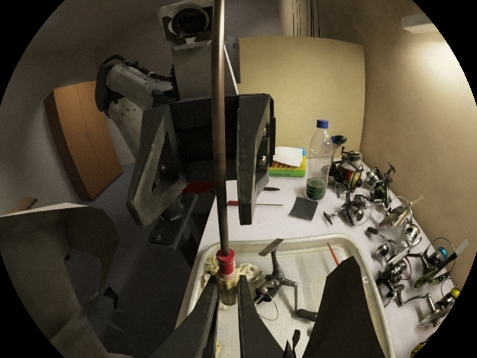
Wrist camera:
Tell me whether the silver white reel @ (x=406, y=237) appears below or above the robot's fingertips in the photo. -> The silver white reel @ (x=406, y=237) appears above the robot's fingertips in the photo.
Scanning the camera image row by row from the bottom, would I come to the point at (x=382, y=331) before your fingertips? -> Yes.
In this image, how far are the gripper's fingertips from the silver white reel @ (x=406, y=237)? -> 40.6 cm in a straight line.
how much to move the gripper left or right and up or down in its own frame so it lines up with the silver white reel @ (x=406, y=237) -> Move 37.9 cm to the right and 11.5 cm down.
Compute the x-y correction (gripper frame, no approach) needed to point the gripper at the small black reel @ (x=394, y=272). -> To line the gripper up with the small black reel @ (x=394, y=272) in its own frame, it should move 29.4 cm to the right and 13.5 cm down.
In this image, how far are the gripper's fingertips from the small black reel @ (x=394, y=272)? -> 32.5 cm in a straight line.
